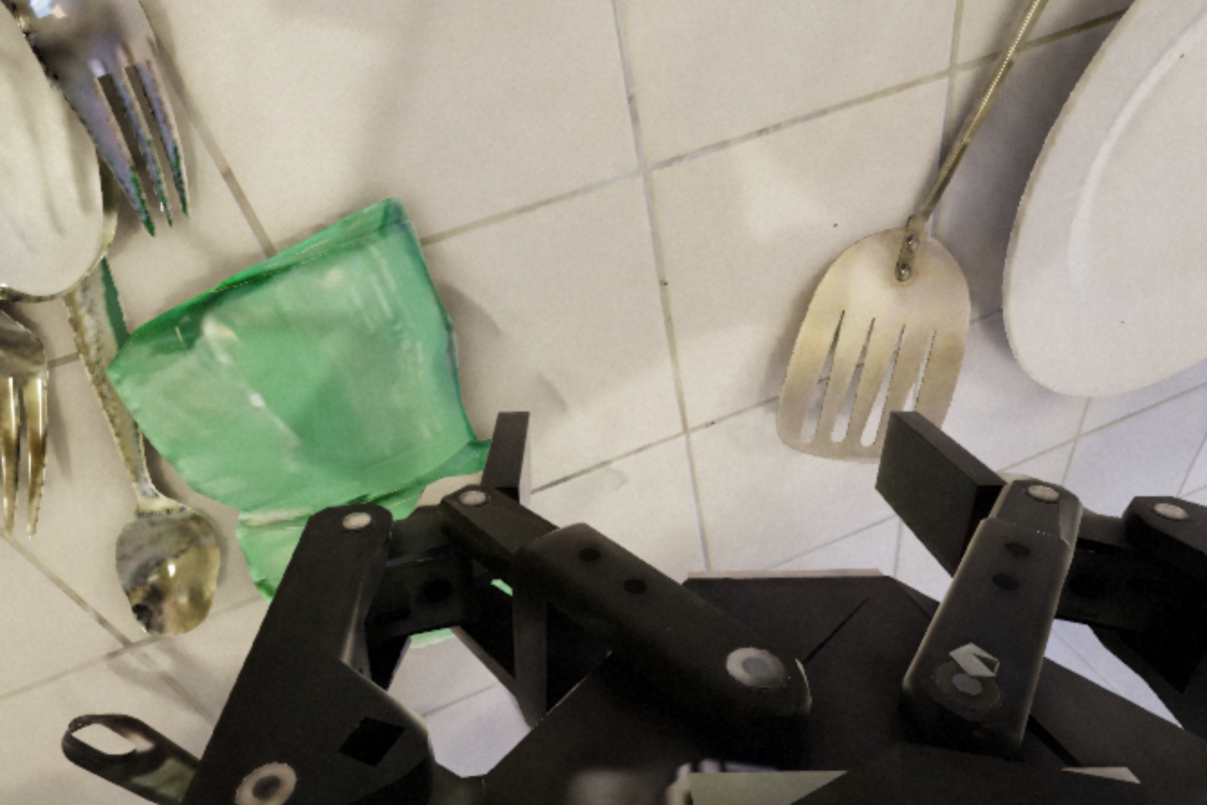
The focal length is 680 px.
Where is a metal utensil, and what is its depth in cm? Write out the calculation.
Pixel: (69, 35)
Opposite edges: (38, 62), (140, 7)
Apparent size = √((140 − 38)² + (62 − 7)²) = 116 px
True size ≈ 2.4 cm
Distance = focal length × true size ÷ apparent size = 680 × 2.4 ÷ 116 = 14.1 cm
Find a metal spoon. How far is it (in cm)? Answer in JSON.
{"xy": [188, 553], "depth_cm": 22.9}
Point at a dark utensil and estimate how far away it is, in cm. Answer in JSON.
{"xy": [141, 773], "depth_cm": 22.9}
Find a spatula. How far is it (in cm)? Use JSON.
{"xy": [888, 269], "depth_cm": 25.3}
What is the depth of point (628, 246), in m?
0.223
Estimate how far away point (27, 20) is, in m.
0.125
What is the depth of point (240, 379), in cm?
17.7
